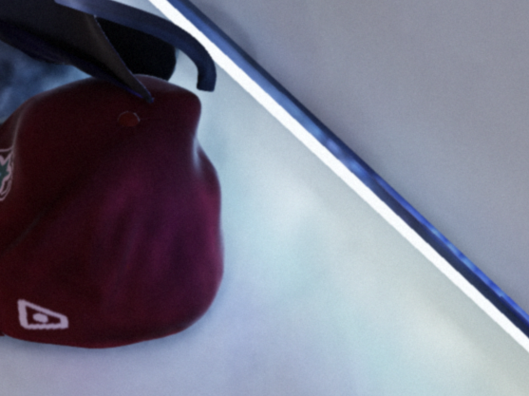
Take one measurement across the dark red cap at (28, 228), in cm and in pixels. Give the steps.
Real size ~ 16.7 cm
Edges: (21, 104), (36, 342)
Apparent size = sqrt((36 - 21)**2 + (342 - 104)**2) = 238 px
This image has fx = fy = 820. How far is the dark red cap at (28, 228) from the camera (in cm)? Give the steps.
Distance = focal length * real size / apparent size = 820 * 16.7 / 238 = 57.5 cm
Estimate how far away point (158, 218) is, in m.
0.546
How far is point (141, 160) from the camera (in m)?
0.529
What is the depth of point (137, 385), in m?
0.571
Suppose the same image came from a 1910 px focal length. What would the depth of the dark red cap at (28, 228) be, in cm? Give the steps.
Distance = focal length * real size / apparent size = 1910 * 16.7 / 238 = 134.0 cm
